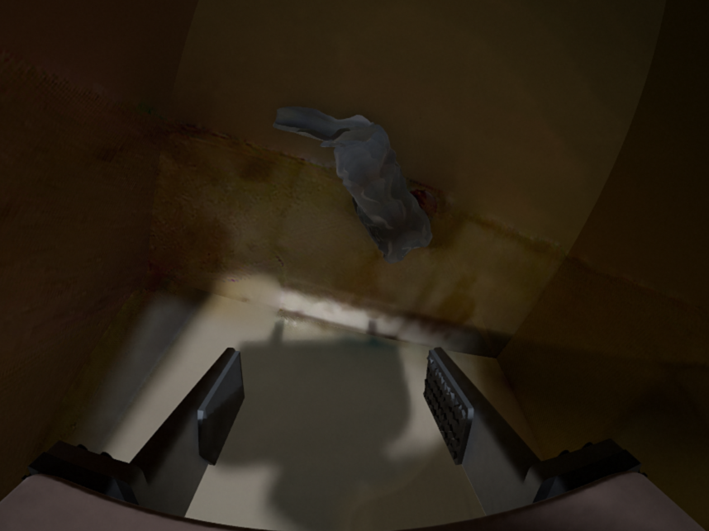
**Distance between end-effector fingertips and the spot at pixel <373, 224>? Use mm.**
About 139 mm.

**In which direction and by how much should the end effector translate sideways to align with the crumpled cloth located at <367, 182>? Use mm.**
Right by 23 mm.

**How far in the gripper's pointing direction does the crumpled cloth located at <367, 182> lie beyond the fingertips? Use mm.**
About 102 mm.

